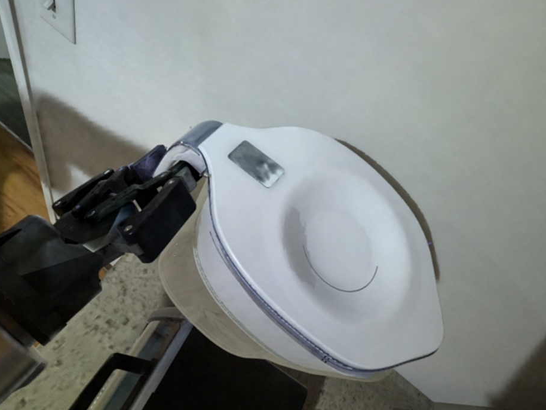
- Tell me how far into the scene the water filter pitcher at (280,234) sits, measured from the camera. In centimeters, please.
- From where the picture was taken, the water filter pitcher at (280,234) is about 23.9 cm away.
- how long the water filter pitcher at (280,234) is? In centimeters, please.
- The longest visible dimension of the water filter pitcher at (280,234) is 21.0 cm.
